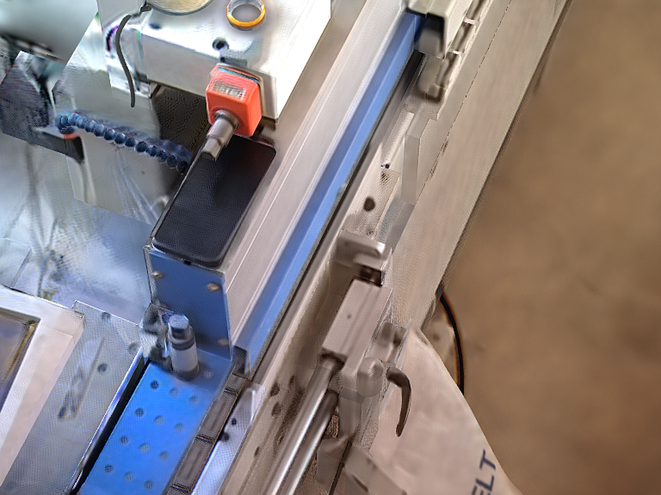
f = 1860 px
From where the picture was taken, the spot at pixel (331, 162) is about 6.8 feet away.
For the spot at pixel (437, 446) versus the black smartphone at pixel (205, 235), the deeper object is the spot at pixel (437, 446).
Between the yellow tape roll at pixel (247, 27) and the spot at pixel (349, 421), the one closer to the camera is the yellow tape roll at pixel (247, 27).
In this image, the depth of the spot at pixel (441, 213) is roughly 9.0 feet.
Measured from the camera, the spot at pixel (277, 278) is 6.5 feet away.
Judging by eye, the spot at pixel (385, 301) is 7.0 feet from the camera.
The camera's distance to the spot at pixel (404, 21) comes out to 7.1 feet.
